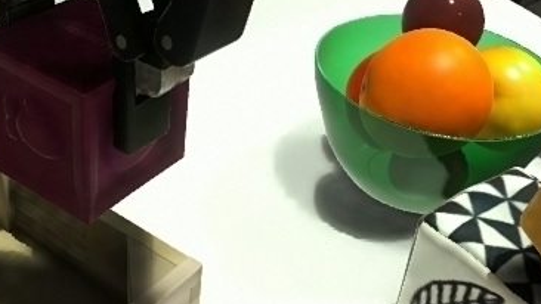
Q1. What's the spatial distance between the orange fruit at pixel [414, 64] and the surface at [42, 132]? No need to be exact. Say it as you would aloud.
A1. Twenty-one centimetres

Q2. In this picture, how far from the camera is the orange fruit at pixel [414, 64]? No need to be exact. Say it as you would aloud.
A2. Thirty-seven centimetres

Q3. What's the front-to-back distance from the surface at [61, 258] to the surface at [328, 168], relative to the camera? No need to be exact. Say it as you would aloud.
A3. Ten centimetres

